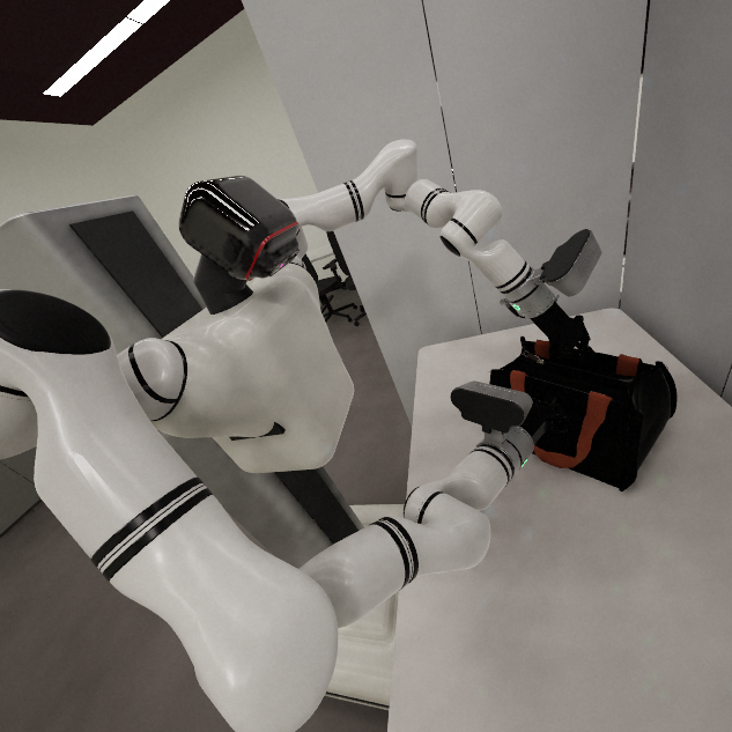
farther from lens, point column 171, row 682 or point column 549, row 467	point column 171, row 682
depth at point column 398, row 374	51.4 in
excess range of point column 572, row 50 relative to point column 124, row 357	13.7 in
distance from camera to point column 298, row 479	25.5 in
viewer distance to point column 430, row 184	20.1 in
